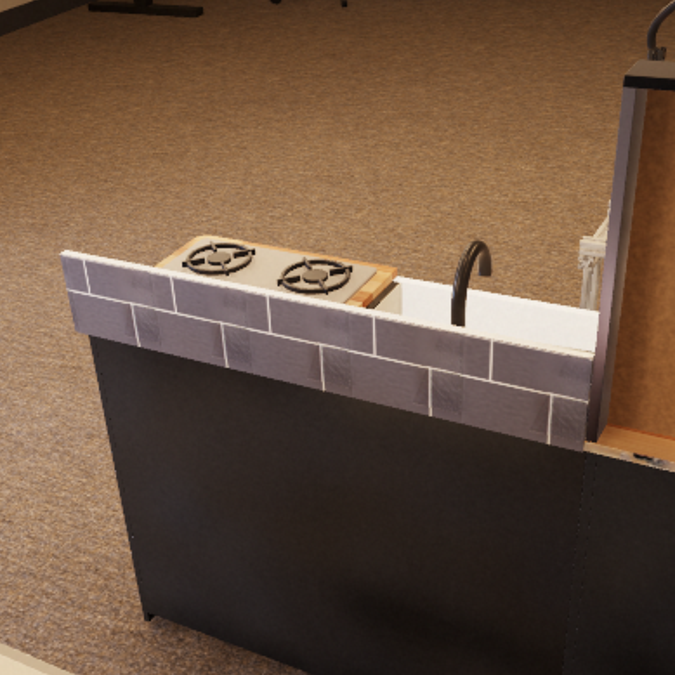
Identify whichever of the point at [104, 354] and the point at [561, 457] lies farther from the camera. The point at [104, 354].
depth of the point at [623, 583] 1127 millimetres.
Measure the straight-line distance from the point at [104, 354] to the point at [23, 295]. 1341 millimetres.
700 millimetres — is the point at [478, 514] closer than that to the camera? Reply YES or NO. NO.
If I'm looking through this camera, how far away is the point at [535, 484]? 1120 millimetres.
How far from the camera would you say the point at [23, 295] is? 2585 millimetres.
